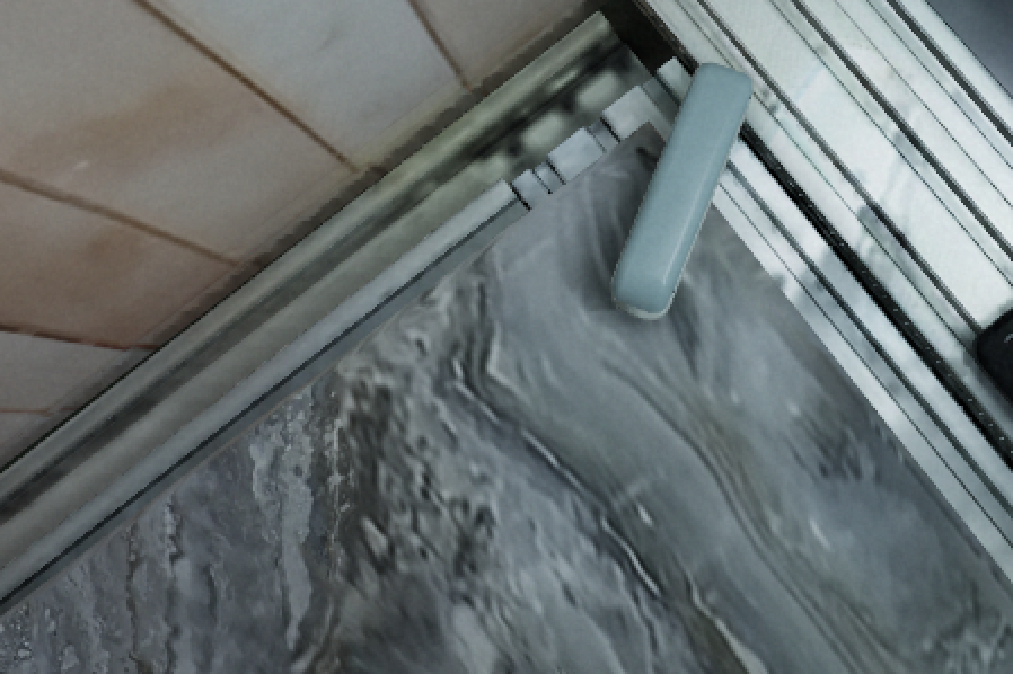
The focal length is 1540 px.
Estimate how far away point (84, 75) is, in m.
0.462
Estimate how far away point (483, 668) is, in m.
0.630
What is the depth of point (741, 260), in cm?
63.5
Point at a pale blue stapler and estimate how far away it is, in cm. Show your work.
Pixel: (689, 190)
Opposite edges: (631, 315), (730, 67)
Apparent span = √((730 − 631)² + (315 − 67)²) = 267 px
Physical span ≈ 10.8 cm
Depth = focal length × physical span / apparent span = 1540 × 10.8 / 267 = 62.3 cm
